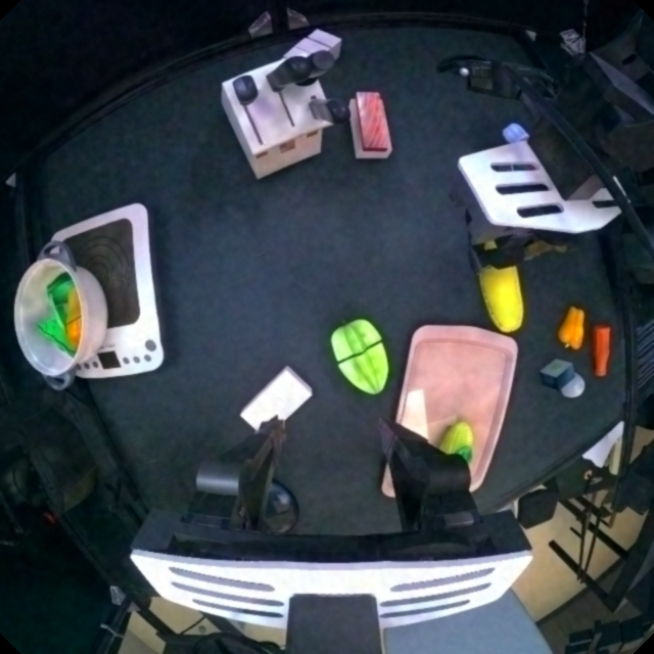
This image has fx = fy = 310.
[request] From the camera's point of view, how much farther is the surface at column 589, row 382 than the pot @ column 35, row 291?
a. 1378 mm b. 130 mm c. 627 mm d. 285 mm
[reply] b
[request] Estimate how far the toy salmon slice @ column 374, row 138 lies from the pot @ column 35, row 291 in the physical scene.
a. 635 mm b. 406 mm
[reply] b
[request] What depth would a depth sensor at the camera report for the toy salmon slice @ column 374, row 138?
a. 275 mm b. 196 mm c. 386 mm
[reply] a
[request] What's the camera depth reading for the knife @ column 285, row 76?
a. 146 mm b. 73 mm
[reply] a
